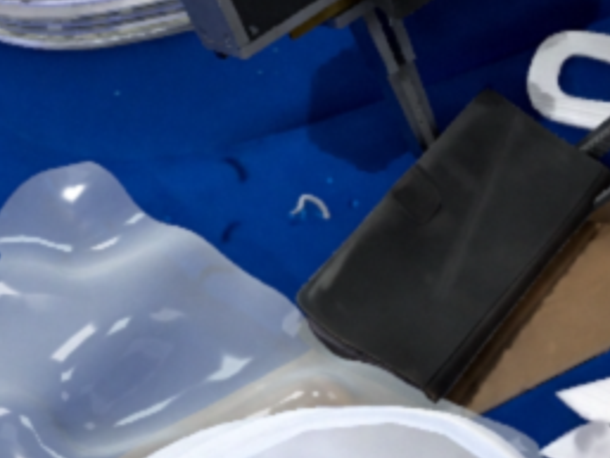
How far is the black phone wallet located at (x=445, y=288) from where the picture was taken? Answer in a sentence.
It's roughly 825 mm from the lens.
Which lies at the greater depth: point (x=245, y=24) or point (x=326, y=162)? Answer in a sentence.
Point (x=326, y=162) is the farther one.
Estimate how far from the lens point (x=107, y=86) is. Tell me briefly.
936 mm from the camera.
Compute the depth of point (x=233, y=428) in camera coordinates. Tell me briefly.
737 mm from the camera.
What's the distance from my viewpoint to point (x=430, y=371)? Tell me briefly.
About 798 mm from the camera.
